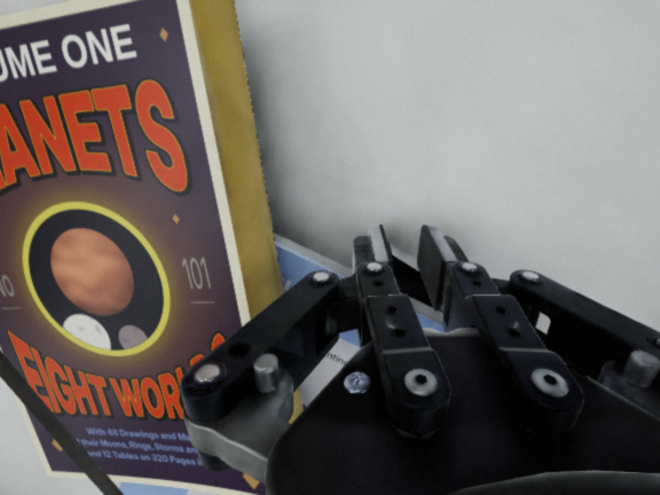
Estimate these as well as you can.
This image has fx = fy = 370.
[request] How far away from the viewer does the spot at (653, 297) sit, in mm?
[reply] The spot at (653, 297) sits about 181 millimeters away.
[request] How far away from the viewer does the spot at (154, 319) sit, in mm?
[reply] The spot at (154, 319) sits about 149 millimeters away.
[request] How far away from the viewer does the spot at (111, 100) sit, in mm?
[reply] The spot at (111, 100) sits about 126 millimeters away.
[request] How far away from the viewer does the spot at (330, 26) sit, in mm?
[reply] The spot at (330, 26) sits about 147 millimeters away.
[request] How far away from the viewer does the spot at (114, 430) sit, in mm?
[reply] The spot at (114, 430) sits about 172 millimeters away.
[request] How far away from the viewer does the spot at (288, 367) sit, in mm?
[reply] The spot at (288, 367) sits about 102 millimeters away.
